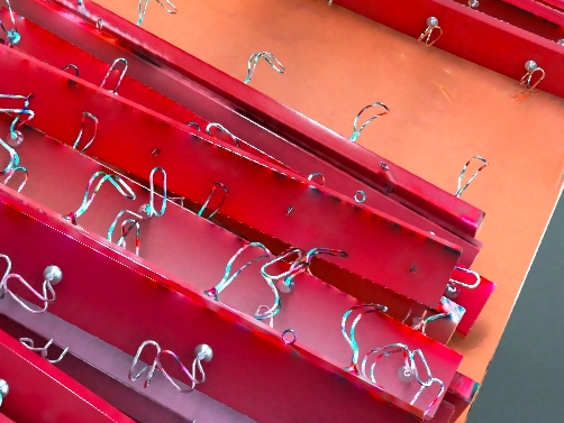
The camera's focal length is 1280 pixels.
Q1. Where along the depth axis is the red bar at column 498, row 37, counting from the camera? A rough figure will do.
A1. 112 centimeters

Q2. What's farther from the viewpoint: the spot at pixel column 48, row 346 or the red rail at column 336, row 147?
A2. The red rail at column 336, row 147

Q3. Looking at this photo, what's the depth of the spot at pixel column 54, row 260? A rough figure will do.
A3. 66 centimeters

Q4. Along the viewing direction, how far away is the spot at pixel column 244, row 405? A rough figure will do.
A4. 65 centimeters

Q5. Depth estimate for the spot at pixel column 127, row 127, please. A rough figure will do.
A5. 82 centimeters

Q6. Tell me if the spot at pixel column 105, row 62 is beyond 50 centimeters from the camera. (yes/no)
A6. Yes

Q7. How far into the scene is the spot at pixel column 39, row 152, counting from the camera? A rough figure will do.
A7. 77 centimeters

